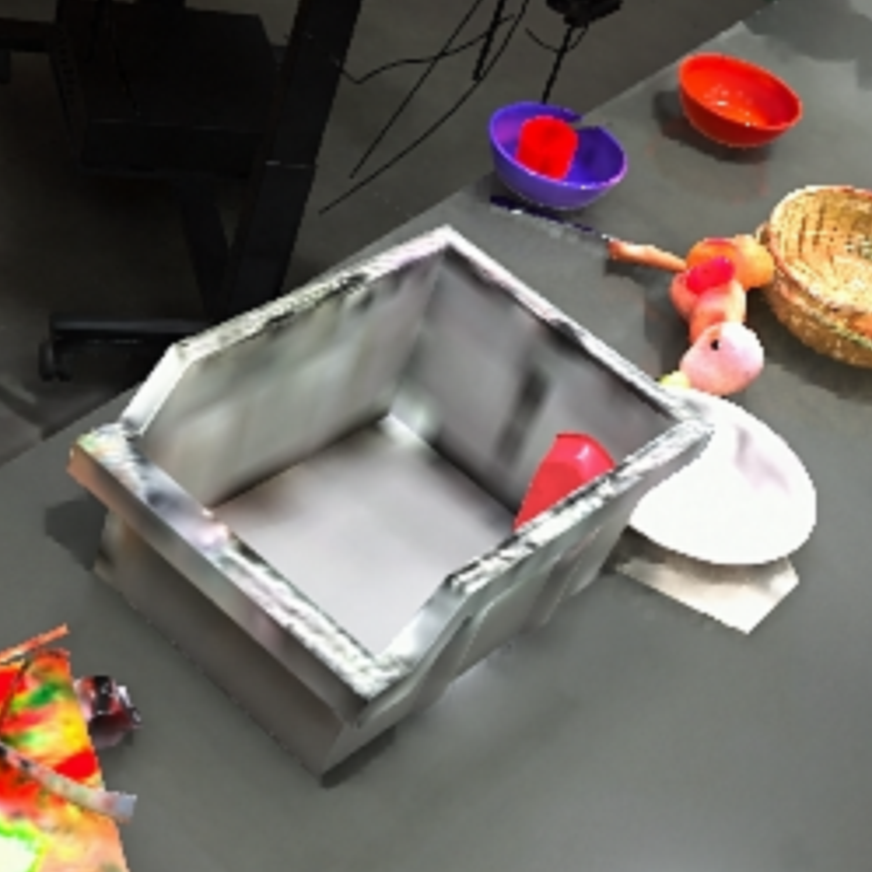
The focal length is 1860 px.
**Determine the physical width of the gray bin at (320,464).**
Maybe 0.37 meters.

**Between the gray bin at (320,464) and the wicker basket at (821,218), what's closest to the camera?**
It's the gray bin.

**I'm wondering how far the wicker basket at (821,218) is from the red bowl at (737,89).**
Estimated: 0.28 meters.

